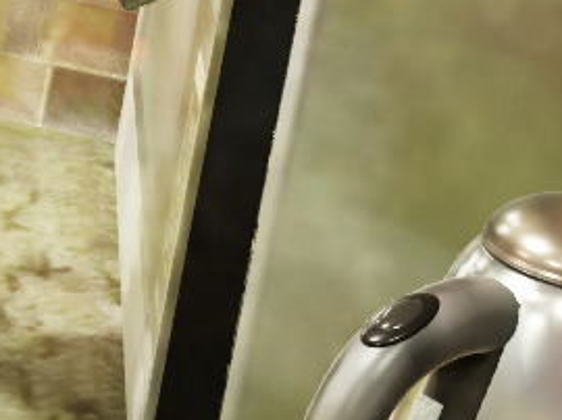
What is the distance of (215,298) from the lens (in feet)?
3.97

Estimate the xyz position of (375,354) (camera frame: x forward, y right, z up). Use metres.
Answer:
(0.981, 0.036, -0.055)

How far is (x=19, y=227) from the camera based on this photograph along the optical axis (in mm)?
1598

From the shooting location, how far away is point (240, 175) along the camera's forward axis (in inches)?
46.86

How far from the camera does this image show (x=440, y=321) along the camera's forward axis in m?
0.99

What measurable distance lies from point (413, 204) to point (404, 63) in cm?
6.9

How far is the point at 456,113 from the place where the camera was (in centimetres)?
118.8

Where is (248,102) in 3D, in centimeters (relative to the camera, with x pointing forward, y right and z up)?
(117.9, -1.5, 4.9)

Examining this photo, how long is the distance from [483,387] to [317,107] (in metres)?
0.21

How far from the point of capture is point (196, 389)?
48.25 inches

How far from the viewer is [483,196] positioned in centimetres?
120.3

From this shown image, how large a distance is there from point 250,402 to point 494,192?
154mm

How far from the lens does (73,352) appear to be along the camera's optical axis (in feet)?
4.69

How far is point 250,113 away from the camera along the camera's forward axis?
1.18 meters

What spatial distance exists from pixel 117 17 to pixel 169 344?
22.86 inches

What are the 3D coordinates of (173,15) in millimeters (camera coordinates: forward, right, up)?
(1433, -59, 108)
